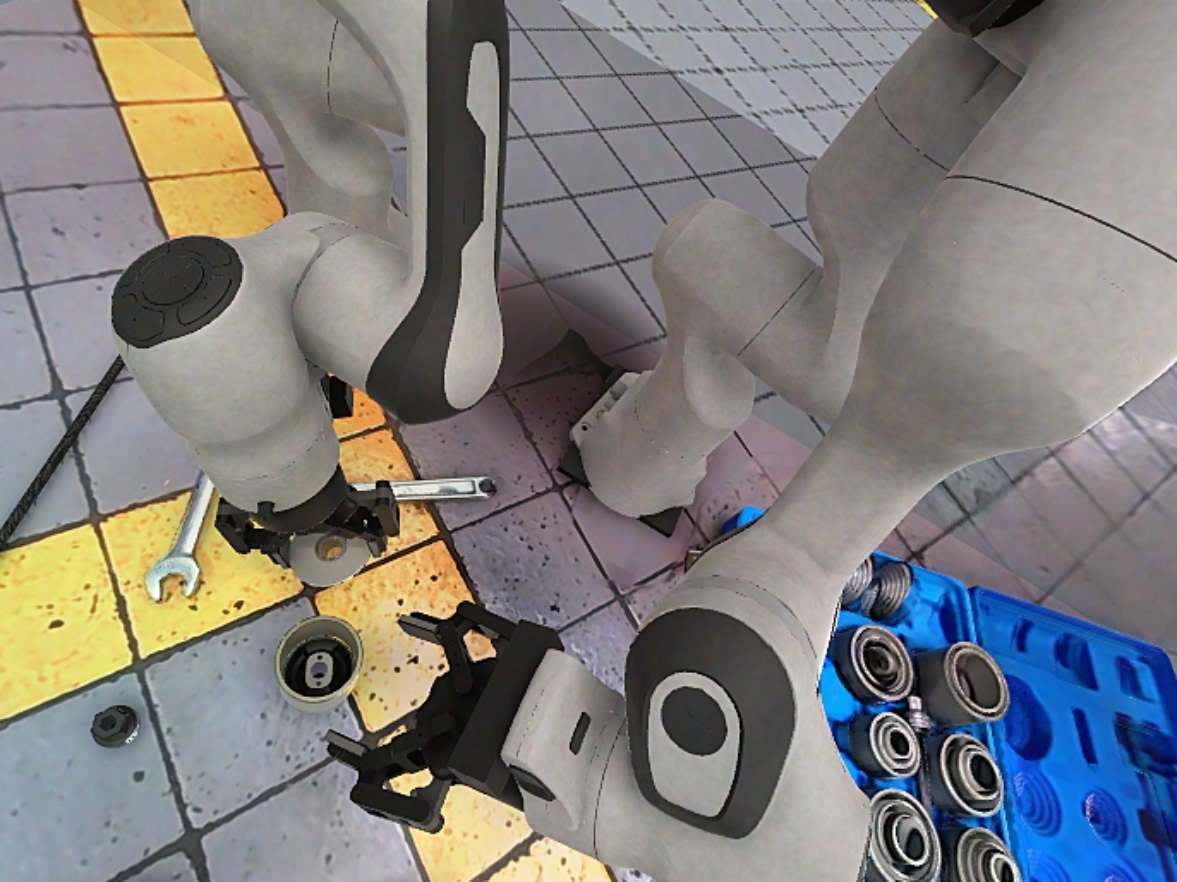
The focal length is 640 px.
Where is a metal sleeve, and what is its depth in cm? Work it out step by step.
Location: (297, 702)
Edges: (319, 616), (319, 712)
Span in the image = 712 - 616 = 96 px
Actual span ≈ 7.9 cm
Distance from the camera = focal length · actual span / span in the image = 640 · 7.9 / 96 = 52.7 cm
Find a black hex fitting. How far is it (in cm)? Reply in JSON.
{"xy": [120, 714], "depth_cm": 53.8}
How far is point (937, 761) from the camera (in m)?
0.72
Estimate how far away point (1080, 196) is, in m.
0.22
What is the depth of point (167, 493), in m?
0.67
